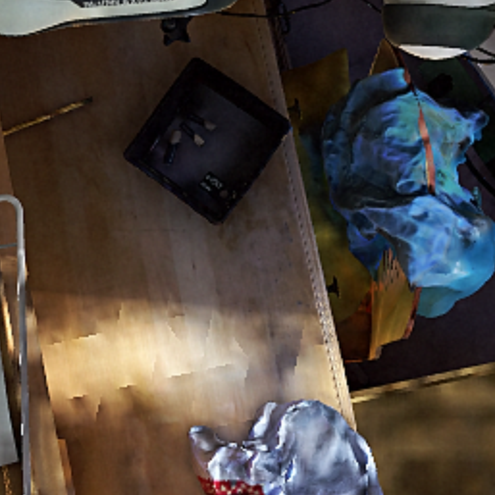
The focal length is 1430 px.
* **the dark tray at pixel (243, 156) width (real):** 0.17 m.
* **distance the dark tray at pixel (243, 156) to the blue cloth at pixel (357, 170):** 0.16 m.
